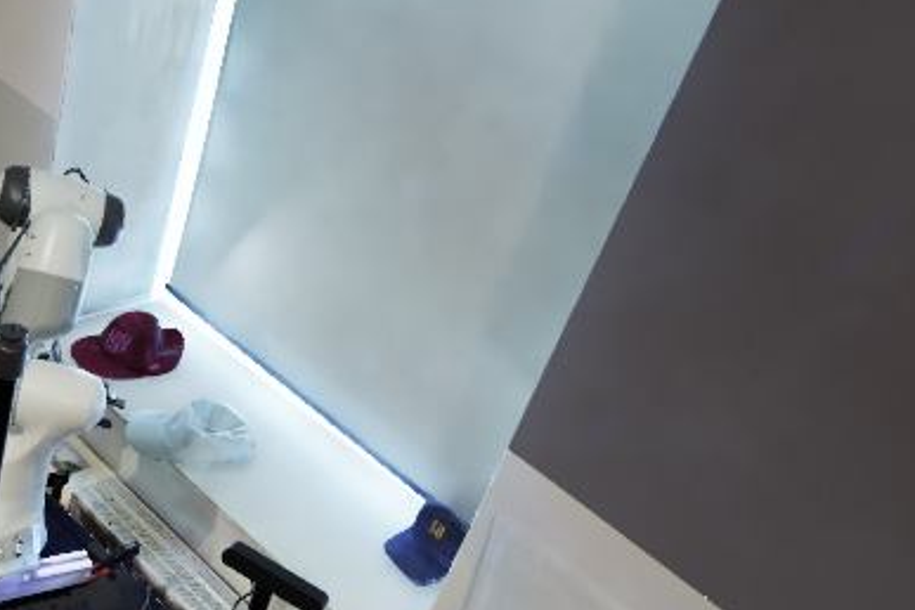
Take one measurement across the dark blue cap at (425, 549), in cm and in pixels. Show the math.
True size ≈ 16.8 cm
Edges: (402, 574), (456, 518)
Size in the image = √((456 - 402)² + (574 - 518)²) = 78 px
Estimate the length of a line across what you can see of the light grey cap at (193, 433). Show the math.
True size ≈ 27.6 cm
Edges: (127, 439), (252, 428)
Size in the image = √((252 - 127)² + (439 - 428)²) = 125 px
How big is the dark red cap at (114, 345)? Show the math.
True size ≈ 27.2 cm
Edges: (71, 345), (184, 345)
Size in the image = 184 - 71 = 113 px
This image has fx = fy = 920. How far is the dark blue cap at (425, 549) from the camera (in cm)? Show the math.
Depth = focal length × true size / size in the image = 920 × 16.8 / 78 = 198.2 cm
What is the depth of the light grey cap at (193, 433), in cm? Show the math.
Depth = focal length × true size / size in the image = 920 × 27.6 / 125 = 203.1 cm
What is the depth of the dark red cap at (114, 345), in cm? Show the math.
Depth = focal length × true size / size in the image = 920 × 27.2 / 113 = 221.5 cm
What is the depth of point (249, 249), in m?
2.315
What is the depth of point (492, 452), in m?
1.976
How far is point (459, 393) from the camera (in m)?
2.004
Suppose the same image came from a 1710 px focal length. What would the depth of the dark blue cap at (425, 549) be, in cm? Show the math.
Depth = focal length × true size / size in the image = 1710 × 16.8 / 78 = 368.3 cm
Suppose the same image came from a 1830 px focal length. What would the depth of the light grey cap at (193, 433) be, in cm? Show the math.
Depth = focal length × true size / size in the image = 1830 × 27.6 / 125 = 404.1 cm
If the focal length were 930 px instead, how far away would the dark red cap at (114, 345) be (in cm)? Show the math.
Depth = focal length × true size / size in the image = 930 × 27.2 / 113 = 223.9 cm
